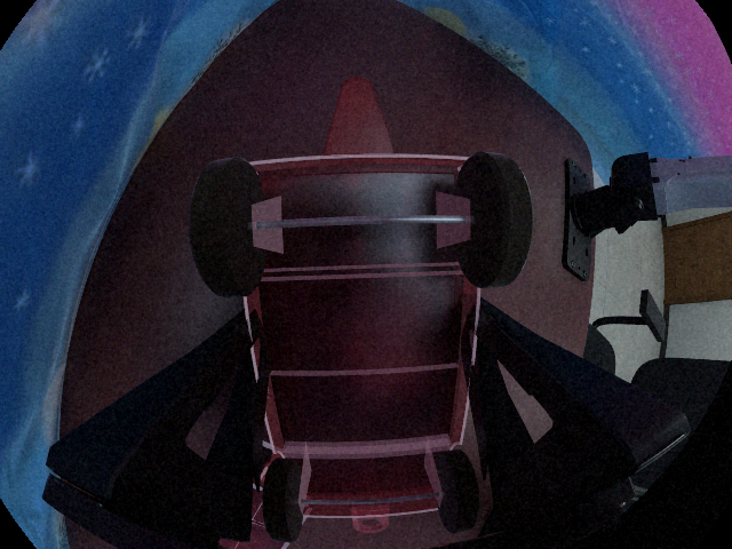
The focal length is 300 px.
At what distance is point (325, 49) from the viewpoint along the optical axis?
0.274 metres

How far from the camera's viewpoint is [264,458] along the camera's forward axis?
0.210 m

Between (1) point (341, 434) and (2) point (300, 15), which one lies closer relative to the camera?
(1) point (341, 434)

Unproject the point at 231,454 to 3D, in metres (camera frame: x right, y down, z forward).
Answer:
(-0.042, 0.056, 0.073)

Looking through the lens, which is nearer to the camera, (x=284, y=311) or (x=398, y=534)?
(x=284, y=311)

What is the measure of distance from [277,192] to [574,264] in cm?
41.1

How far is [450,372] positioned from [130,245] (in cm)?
25.6

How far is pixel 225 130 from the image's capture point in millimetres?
231

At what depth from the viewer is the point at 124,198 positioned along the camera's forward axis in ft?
0.638

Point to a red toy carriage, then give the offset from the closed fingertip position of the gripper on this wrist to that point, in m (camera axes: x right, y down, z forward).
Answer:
[359,356], offset (-0.001, 0.016, 0.005)

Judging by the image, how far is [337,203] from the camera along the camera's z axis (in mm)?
96

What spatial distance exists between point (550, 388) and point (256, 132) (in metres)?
0.283

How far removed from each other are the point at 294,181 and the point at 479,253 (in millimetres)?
64

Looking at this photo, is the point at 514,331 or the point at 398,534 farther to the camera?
the point at 398,534

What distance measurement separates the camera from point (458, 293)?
10.4 centimetres

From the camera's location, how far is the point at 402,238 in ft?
0.326

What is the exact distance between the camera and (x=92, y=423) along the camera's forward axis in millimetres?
34

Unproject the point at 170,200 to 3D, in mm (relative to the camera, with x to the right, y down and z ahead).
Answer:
(-167, -63, 210)
